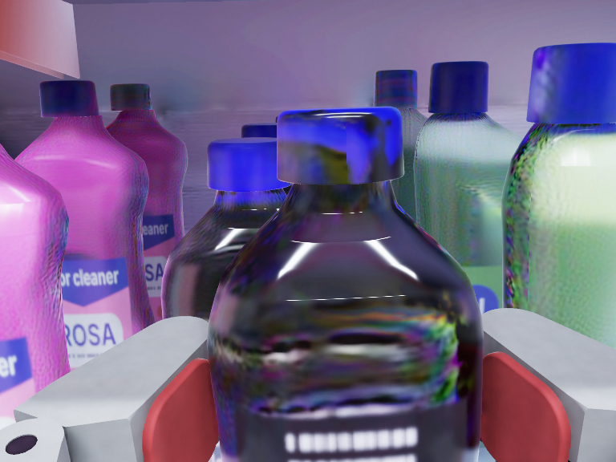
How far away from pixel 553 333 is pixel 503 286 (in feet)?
0.257

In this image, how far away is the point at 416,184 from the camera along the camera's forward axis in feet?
1.078

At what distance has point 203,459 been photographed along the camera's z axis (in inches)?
6.09

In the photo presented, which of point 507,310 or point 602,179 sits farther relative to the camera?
point 602,179

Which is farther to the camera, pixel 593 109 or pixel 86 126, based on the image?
pixel 86 126

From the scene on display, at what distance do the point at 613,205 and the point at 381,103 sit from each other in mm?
236

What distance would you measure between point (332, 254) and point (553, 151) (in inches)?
4.12

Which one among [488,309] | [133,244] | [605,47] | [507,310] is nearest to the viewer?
[507,310]

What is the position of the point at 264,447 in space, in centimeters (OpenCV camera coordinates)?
(-1.1, 5.3, 14.3)

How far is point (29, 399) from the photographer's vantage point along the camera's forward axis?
0.133 meters

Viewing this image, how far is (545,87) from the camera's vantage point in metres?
0.203

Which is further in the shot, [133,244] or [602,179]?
[133,244]

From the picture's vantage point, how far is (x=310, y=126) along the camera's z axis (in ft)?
0.442

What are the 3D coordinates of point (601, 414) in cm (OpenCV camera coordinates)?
(6.2, 3.9, 12.4)

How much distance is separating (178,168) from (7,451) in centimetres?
36.2

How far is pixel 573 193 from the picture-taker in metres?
0.197

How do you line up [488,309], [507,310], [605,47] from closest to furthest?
[507,310] < [605,47] < [488,309]

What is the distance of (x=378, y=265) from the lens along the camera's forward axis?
0.137 meters

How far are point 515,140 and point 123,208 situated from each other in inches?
8.69

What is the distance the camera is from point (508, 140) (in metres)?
0.308

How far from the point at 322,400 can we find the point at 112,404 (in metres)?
0.048

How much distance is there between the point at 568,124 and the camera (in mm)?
202

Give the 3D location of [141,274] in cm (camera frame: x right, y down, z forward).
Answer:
(-10.3, 2.7, 36.3)
